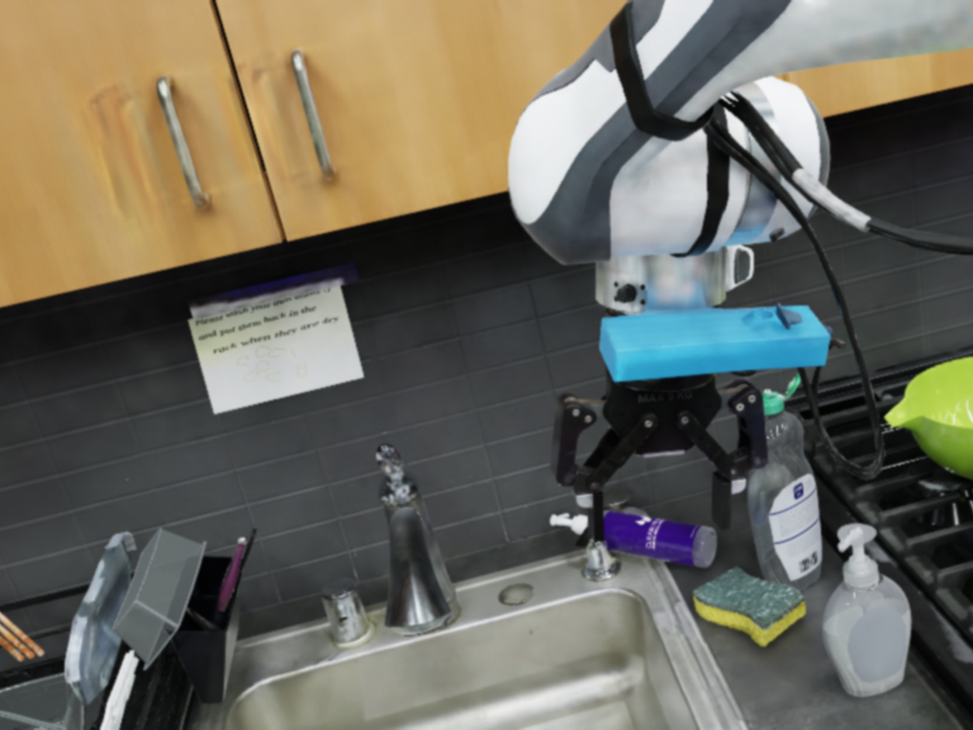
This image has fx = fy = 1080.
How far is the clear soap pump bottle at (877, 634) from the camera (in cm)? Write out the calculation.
Real span ≈ 8.4 cm
Edges: (822, 634), (910, 634)
Span in the image = 910 - 822 = 88 px
Depth = focal length · real span / span in the image = 1080 · 8.4 / 88 = 103.1 cm
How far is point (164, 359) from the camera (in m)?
1.23
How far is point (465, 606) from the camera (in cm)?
127.3
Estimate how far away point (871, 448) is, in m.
1.31
